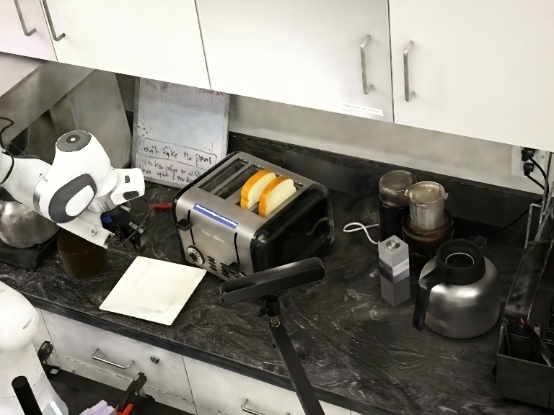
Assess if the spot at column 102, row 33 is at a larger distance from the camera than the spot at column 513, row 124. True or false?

true

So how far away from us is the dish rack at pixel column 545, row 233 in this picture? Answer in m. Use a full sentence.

The depth at the dish rack at pixel column 545, row 233 is 2.01 m.

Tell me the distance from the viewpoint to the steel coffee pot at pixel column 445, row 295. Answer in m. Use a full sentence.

The depth of the steel coffee pot at pixel column 445, row 295 is 1.91 m.

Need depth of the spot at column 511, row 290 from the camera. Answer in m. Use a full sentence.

The spot at column 511, row 290 appears at a camera distance of 1.75 m.

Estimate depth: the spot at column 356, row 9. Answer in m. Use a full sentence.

The range from the camera to the spot at column 356, row 9 is 1.68 m.

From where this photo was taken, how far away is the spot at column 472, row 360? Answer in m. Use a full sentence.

The range from the camera to the spot at column 472, row 360 is 1.92 m.

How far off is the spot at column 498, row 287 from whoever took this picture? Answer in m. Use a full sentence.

Looking through the camera, the spot at column 498, row 287 is about 1.93 m away.

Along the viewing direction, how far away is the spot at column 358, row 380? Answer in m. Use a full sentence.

The range from the camera to the spot at column 358, row 380 is 1.91 m.

